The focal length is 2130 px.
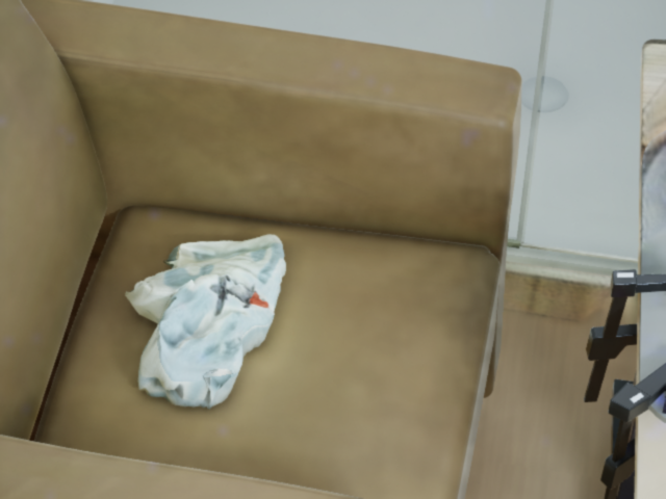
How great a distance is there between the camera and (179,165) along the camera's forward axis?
2739mm

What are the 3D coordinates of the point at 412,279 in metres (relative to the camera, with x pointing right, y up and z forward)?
(0.101, -0.038, 2.697)

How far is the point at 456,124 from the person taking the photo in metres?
2.585

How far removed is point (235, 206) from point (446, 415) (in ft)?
1.402

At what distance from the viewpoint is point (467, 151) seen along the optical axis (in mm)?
2618

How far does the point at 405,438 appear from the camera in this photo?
8.333 ft

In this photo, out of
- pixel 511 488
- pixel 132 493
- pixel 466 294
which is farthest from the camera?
pixel 511 488

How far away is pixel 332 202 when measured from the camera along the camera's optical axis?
8.980ft

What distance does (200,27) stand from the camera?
104.31 inches

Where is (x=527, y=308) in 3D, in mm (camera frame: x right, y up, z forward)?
(298, -90, 3266)

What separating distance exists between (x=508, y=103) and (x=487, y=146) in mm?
58

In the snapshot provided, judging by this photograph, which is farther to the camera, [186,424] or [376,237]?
[376,237]

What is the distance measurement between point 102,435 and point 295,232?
0.386 meters

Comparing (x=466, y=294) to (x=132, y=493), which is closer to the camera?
(x=132, y=493)

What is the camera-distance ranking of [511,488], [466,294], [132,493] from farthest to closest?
[511,488] > [466,294] > [132,493]

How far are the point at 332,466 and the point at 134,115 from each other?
518 mm

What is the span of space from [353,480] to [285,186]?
0.429 meters

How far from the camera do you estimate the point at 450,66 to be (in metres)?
2.619

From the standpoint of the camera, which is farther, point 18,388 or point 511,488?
point 511,488

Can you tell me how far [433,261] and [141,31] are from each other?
47.1cm

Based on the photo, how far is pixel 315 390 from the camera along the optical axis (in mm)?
2586

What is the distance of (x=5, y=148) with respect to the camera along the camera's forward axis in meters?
2.479

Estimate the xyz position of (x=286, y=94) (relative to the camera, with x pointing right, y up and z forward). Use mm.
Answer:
(-57, 190, 2604)
